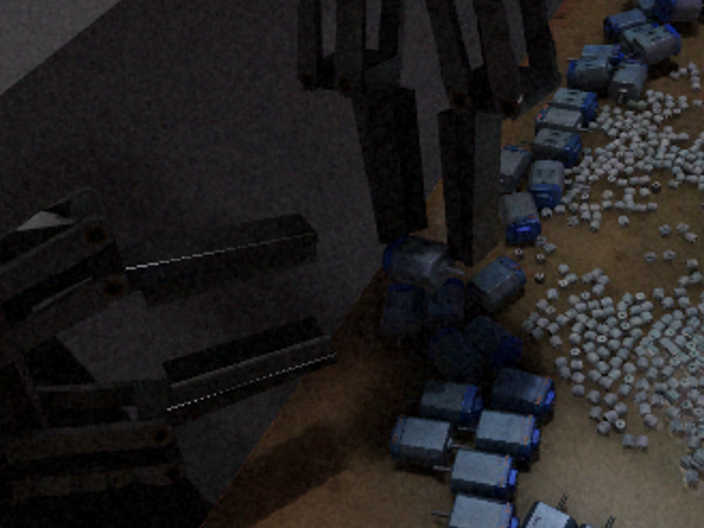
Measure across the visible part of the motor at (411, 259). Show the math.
Physical size ≈ 3.4 cm
Endpoints: (383, 253), (463, 271)
Size in pixels = √((463 - 383)² + (271 - 253)²) = 82 px
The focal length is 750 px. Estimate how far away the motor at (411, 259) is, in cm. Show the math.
Depth = focal length × physical size / size in pixels = 750 × 3.4 / 82 = 31.1 cm
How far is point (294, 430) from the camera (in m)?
0.35
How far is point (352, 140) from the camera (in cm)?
169.6
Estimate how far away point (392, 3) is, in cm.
27.9
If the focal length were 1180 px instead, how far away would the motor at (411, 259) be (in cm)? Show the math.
Depth = focal length × physical size / size in pixels = 1180 × 3.4 / 82 = 48.9 cm
